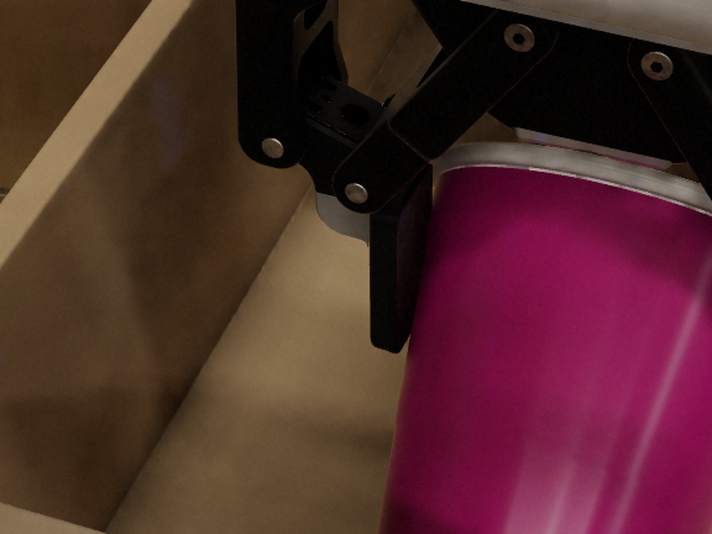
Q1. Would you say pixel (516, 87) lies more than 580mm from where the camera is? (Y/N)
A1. N

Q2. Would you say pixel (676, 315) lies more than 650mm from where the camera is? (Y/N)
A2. N

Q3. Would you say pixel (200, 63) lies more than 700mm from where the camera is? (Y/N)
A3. N

